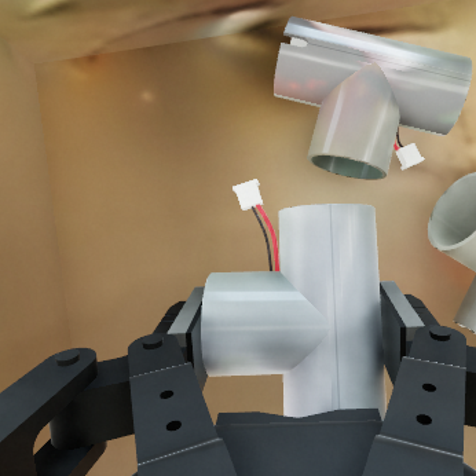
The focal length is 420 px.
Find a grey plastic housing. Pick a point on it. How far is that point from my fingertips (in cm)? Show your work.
Where the fingertips would meet: pixel (295, 313), depth ≈ 14.8 cm
Grey plastic housing: pixel (257, 317), depth ≈ 12.4 cm
Ahead = object depth - fingertip depth = 12.4 - 14.8 = -2.4 cm
Right of the fingertips ≈ -1.1 cm
Down from the fingertips ≈ -0.5 cm
Distance = sqrt(ahead^2 + right^2 + down^2) = sqrt((-2.4)^2 + (-1.1)^2 + (-0.5)^2) = 2.7 cm
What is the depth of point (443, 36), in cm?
19.5
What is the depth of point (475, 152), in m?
0.19
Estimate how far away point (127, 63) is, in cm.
19.5
